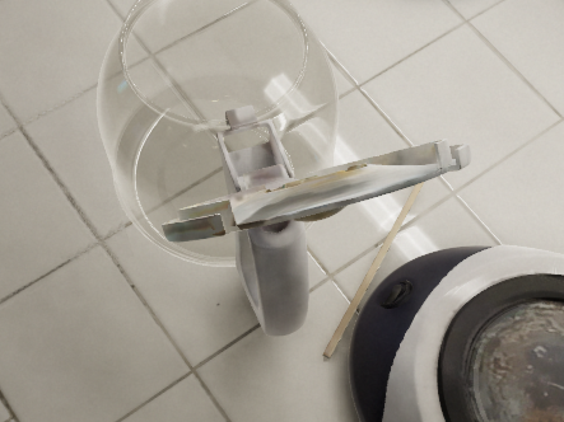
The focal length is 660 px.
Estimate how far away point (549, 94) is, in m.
0.508
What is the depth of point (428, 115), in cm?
49.6
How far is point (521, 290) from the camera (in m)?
0.391
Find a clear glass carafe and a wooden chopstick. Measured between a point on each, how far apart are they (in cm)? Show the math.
Clear glass carafe: at (225, 186), depth ~ 34.9 cm
Wooden chopstick: at (373, 268), depth ~ 44.7 cm
Offset across the image ~ 9.7 cm
Depth offset = 44.7 - 34.9 = 9.8 cm
Straight-line distance = sqrt(offset across the image**2 + depth offset**2) = sqrt(9.7**2 + 9.8**2) = 13.8 cm
